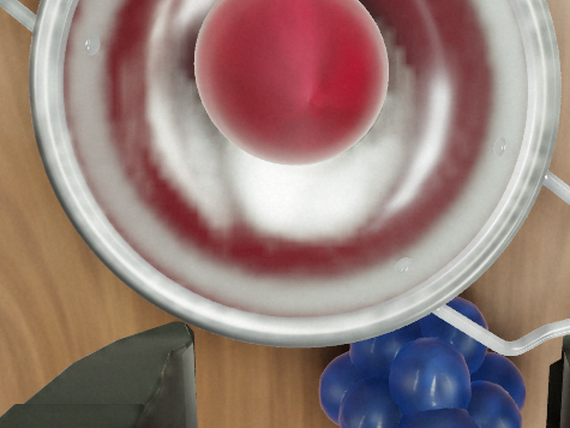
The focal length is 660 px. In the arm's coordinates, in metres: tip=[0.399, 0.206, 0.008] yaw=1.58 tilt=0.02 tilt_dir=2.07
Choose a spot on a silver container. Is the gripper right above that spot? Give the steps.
Silver container: pixel (450, 63)
Going straight down, the gripper lands at: (367, 269)
Error right in the image ~ 0.018 m
Error up in the image ~ 0.044 m
Image right, in the arm's axes = (cos(yaw), sin(yaw)) = (cos(1.58), sin(1.58)) = (-0.009, 1.000)
Image up, in the arm's axes = (-sin(yaw), cos(yaw)) = (-1.000, -0.009)
Move = error right * image right + error up * image up = 0.018 * (-0.009, 1.000) + 0.044 * (-1.000, -0.009) = (-0.044, 0.018) m
Target = tip + move = (0.399, 0.206) + (-0.044, 0.018) = (0.355, 0.224) m
Length of the move = sqrt((-0.044)**2 + 0.018**2) = 0.048 m
Lined up (within 0.02 m)? 0.048 >= 0.02, so no
